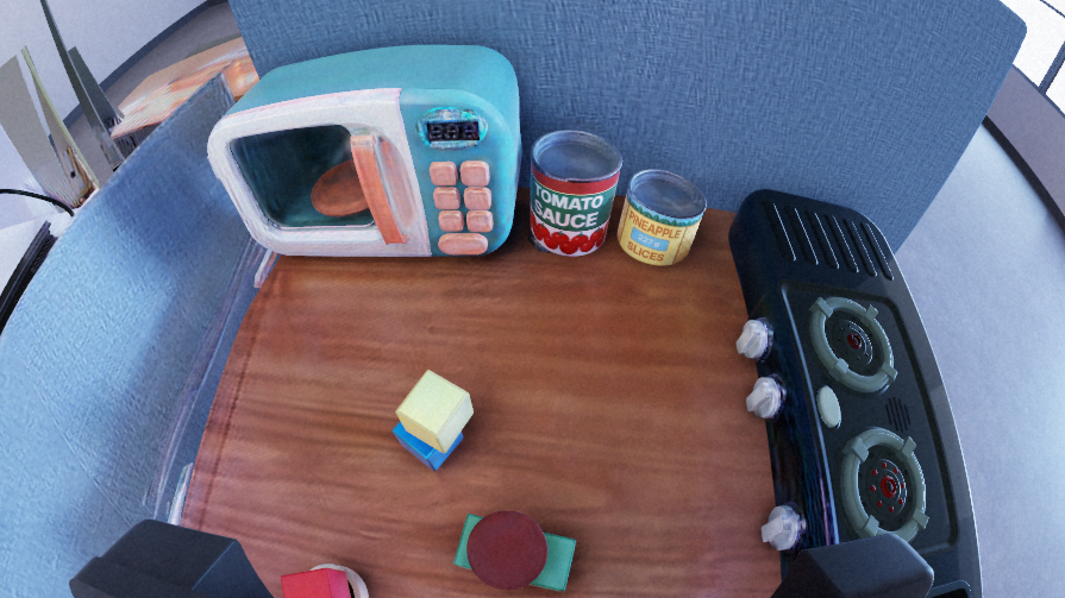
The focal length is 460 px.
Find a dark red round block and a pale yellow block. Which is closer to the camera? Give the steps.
Dark red round block: pixel (514, 547), depth ≈ 22.1 cm
Pale yellow block: pixel (432, 398), depth ≈ 24.4 cm
Comparison: 22.1 < 24.4
Closer: dark red round block
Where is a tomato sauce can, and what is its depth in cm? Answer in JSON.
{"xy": [561, 203], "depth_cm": 32.3}
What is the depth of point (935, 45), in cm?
20.1
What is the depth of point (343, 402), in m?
0.306
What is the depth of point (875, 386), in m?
0.267
